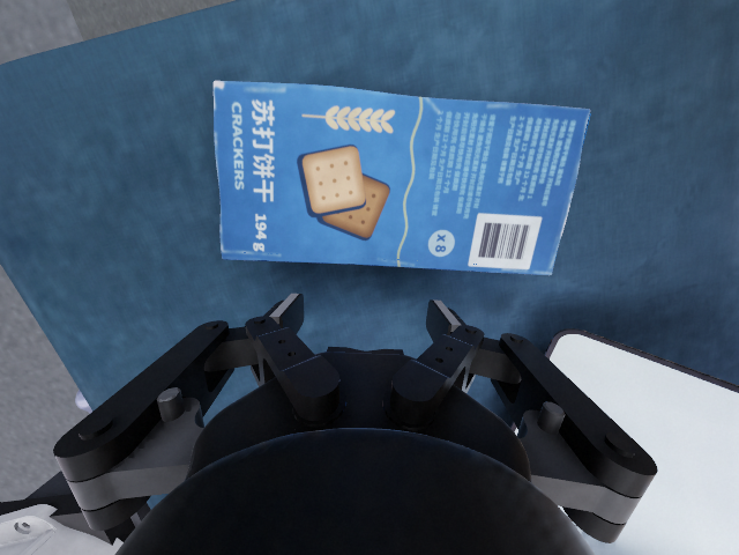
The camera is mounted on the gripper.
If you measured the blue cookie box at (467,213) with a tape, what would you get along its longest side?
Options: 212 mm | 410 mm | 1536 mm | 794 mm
212 mm

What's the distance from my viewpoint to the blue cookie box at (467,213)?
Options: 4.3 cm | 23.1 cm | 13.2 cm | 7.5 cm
13.2 cm

